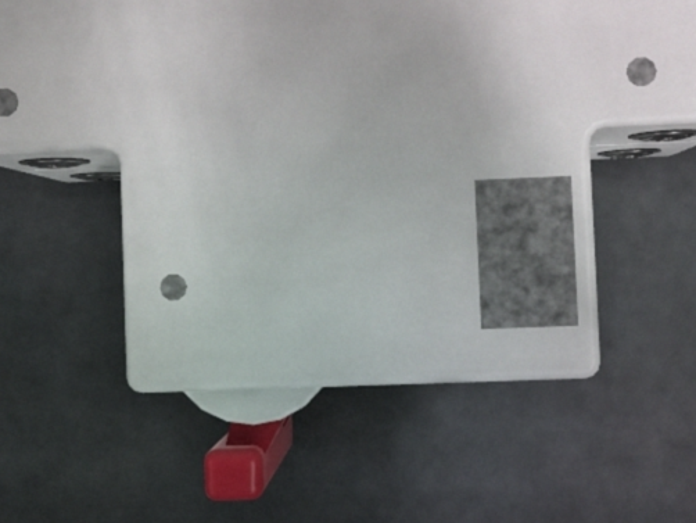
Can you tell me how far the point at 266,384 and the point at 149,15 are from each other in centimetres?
3.7

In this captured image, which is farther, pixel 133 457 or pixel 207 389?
pixel 133 457

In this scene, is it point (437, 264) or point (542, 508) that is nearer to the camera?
point (437, 264)

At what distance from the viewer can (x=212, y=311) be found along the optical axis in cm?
10.6

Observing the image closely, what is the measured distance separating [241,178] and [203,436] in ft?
0.16

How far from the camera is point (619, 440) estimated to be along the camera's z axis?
0.462 ft

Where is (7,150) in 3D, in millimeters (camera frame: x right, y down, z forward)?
(-33, -11, 108)

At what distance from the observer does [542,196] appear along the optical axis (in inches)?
4.12

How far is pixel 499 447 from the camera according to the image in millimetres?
142

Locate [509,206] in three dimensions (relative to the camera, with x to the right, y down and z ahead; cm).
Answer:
(1.5, -0.5, 10.5)

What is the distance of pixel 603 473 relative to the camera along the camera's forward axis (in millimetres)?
141

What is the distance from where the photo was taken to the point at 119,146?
0.11 meters

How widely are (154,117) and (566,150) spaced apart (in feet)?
0.13

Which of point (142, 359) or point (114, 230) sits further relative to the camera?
point (114, 230)

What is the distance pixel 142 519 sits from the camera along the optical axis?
144 mm

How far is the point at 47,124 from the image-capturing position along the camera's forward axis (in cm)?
10.7

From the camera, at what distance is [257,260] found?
0.348 feet

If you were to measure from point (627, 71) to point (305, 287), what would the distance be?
36 millimetres

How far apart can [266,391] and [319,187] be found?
20 millimetres

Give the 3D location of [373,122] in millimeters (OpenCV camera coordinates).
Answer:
(2, -13, 106)

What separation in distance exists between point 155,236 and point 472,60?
0.113 feet
